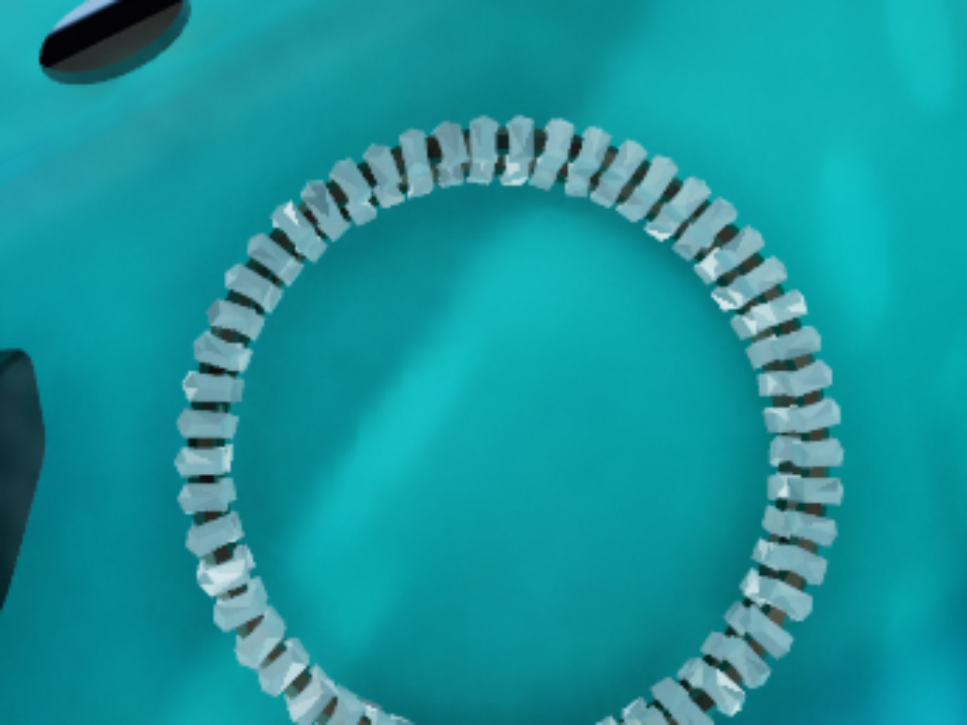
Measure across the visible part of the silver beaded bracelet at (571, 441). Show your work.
Actual size ≈ 6.2 cm
Opposite edges: (188, 441), (839, 441)
Apparent size = 839 - 188 = 651 px
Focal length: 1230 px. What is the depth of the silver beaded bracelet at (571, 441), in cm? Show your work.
Distance = focal length × actual size / apparent size = 1230 × 6.2 / 651 = 11.7 cm
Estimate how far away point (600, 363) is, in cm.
13.0
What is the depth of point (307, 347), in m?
0.128
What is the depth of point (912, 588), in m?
0.128
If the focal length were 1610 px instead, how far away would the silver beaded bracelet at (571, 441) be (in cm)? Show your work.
Distance = focal length × actual size / apparent size = 1610 × 6.2 / 651 = 15.3 cm
